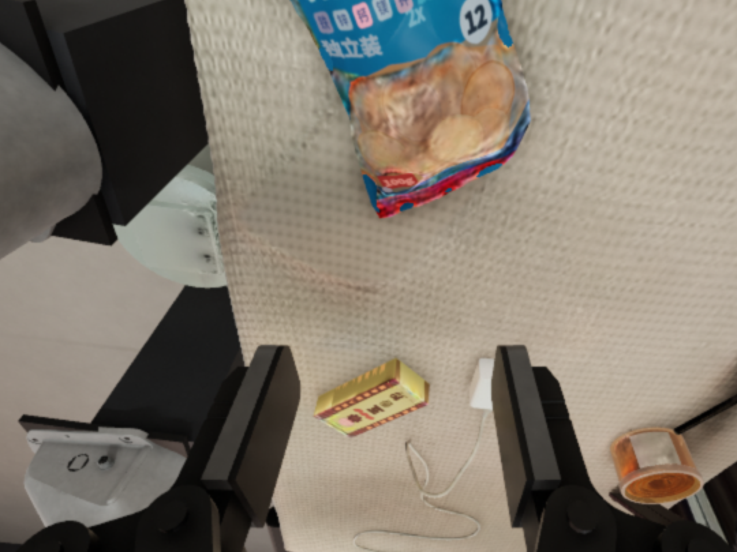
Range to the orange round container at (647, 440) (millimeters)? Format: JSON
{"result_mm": 452}

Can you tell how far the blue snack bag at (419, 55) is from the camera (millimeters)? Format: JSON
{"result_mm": 221}

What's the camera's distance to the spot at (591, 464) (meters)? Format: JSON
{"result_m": 0.534}

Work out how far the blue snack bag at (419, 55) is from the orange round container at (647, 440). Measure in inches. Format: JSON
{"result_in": 19.1}

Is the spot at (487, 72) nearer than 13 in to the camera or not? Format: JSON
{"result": true}

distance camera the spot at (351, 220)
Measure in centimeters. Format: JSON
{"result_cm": 34.0}

